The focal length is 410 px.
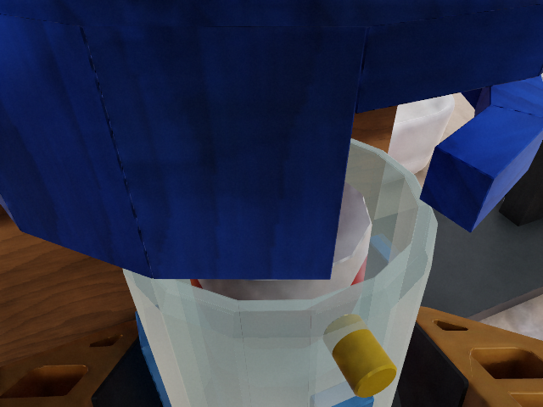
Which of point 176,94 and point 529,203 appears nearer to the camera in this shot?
point 176,94

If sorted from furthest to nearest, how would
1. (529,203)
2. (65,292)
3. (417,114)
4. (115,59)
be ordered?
(417,114)
(529,203)
(65,292)
(115,59)

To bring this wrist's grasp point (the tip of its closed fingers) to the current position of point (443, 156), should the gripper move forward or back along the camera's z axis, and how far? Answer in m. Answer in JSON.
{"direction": "back", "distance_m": 0.064}

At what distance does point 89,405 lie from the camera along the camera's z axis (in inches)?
2.41

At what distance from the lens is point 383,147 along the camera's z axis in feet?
0.41

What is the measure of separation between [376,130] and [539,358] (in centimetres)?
7.1

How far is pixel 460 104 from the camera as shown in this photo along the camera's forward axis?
1.012ft

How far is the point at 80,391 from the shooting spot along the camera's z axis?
0.06 meters

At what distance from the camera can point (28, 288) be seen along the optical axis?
0.10 m

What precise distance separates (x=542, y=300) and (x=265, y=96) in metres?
0.19

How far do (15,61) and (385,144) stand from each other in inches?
4.47

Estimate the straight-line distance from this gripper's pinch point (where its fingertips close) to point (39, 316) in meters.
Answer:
0.07

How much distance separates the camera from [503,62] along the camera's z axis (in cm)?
2.2

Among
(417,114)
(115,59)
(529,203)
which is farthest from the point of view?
(417,114)

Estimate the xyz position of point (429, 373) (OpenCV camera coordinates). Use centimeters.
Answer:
(2.8, 3.1, 7.3)

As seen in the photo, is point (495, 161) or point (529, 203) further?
point (529, 203)

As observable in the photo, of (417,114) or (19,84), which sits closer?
(19,84)

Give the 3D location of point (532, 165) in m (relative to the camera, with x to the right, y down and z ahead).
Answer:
(0.113, -0.016, 0.175)

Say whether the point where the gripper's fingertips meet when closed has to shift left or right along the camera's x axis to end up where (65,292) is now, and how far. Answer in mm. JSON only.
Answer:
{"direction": "left", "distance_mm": 57}

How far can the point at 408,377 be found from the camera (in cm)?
8.4

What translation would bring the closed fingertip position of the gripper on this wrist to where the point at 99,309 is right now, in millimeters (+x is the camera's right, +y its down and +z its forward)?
(-52, 1, 22)

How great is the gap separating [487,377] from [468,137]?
0.148ft

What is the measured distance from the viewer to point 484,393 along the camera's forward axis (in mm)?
58

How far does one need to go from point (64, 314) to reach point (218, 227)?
10.8 cm

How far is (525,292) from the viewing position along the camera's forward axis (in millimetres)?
160

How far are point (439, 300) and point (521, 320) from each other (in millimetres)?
35

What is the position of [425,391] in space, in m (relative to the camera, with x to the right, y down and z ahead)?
(0.029, 0.035, 0.075)
